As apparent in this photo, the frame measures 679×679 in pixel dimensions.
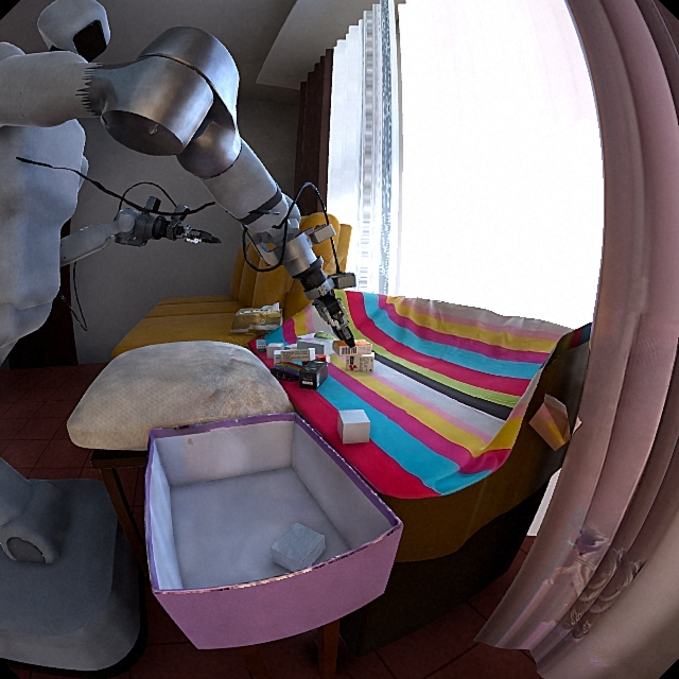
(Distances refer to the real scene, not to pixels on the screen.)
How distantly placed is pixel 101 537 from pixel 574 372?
41.92 inches

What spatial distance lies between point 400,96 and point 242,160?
5.556 ft

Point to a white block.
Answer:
(306,542)

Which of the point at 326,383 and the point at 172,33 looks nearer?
the point at 172,33

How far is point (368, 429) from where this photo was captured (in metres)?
0.448

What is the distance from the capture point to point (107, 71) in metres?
0.144

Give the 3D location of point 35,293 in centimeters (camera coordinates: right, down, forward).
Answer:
(-50.1, -7.6, 35.7)

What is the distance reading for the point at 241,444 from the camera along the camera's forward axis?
0.502 m

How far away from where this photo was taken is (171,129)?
18.8 centimetres

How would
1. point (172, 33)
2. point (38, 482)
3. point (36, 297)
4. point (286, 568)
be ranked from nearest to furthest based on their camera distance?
point (172, 33), point (286, 568), point (36, 297), point (38, 482)

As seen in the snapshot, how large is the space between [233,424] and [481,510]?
41.9 cm

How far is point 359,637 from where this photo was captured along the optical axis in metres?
0.465

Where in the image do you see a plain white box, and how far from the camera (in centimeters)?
(351,421), 44.6 centimeters

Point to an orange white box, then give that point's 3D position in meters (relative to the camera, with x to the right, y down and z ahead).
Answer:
[337, 346], at (-0.003, 0.014, 0.649)

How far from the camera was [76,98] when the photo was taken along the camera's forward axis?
15.0 cm

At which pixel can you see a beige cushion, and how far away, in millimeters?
(149, 376), 496 millimeters

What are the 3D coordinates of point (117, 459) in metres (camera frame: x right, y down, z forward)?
(-0.403, 0.219, 0.457)

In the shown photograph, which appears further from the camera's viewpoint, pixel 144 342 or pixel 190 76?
pixel 144 342

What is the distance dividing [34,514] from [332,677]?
732 mm

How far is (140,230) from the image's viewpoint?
72.9 centimetres

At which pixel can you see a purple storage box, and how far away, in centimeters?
(198, 506), 41.7 centimeters

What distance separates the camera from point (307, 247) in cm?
56.1
